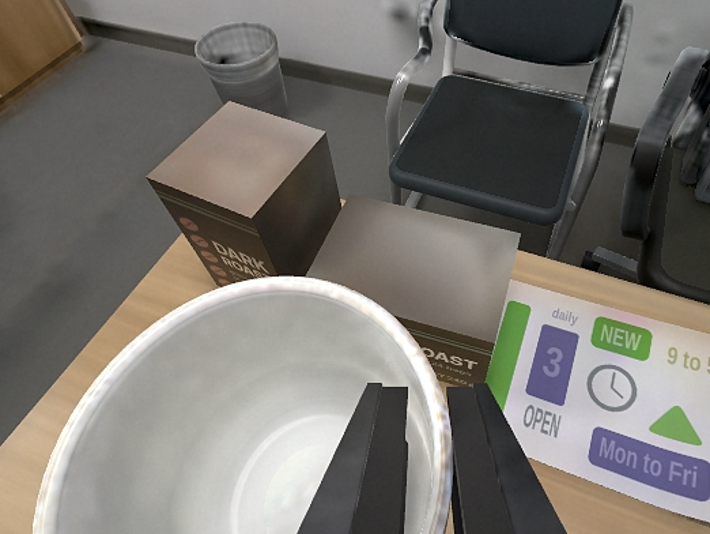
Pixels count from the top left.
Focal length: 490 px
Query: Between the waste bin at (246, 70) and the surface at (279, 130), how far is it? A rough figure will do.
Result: Roughly 136 cm
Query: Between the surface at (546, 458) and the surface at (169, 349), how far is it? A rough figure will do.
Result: Roughly 33 cm
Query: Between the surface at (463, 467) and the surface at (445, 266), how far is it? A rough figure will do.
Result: Roughly 27 cm
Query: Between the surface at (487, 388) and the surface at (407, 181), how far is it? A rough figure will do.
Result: Roughly 102 cm
